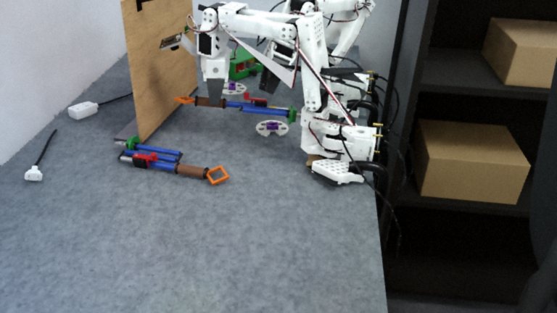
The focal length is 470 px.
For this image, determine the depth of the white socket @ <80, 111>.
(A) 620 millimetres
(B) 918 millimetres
B
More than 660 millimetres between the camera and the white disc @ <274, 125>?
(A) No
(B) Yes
B
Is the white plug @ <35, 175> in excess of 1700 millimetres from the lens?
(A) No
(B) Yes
A
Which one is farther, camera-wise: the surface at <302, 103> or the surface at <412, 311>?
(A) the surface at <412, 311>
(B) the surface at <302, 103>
A
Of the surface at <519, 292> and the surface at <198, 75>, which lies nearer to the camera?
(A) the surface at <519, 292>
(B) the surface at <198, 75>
B
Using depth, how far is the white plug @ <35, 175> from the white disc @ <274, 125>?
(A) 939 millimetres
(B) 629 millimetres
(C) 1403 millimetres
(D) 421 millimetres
D
